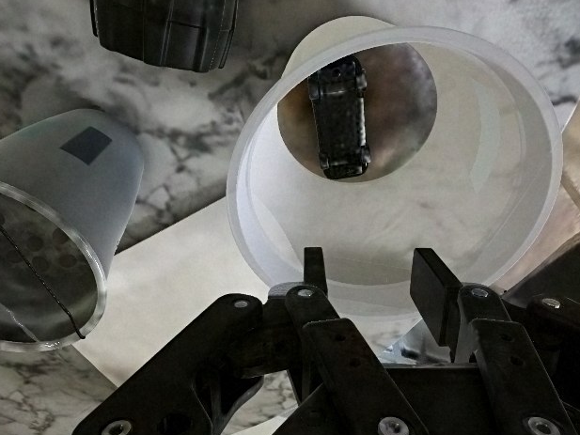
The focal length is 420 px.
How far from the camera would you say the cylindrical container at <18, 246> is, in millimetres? 179 mm
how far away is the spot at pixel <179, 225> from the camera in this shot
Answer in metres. 0.313 m
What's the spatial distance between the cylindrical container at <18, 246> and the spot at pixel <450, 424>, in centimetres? 17.8 cm
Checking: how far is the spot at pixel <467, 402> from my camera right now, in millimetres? 83 mm
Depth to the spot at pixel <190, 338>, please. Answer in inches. 4.0 in
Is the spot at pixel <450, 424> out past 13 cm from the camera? no
